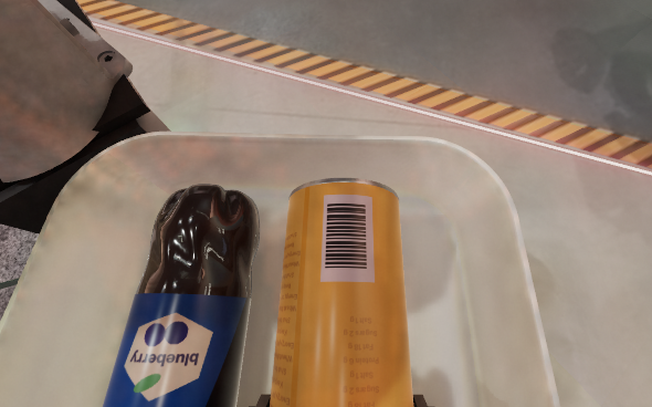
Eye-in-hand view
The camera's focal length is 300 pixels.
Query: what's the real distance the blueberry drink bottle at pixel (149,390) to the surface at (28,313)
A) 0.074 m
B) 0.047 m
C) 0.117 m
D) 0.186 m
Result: A)
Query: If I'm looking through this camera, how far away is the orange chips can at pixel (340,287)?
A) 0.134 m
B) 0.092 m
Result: A)
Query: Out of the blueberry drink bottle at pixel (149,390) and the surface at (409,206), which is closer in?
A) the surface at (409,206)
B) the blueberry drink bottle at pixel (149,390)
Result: B)
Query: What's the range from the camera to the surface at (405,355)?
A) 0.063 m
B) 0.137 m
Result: B)
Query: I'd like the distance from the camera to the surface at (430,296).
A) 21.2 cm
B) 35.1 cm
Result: A)
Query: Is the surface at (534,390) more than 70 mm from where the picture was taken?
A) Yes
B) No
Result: A)
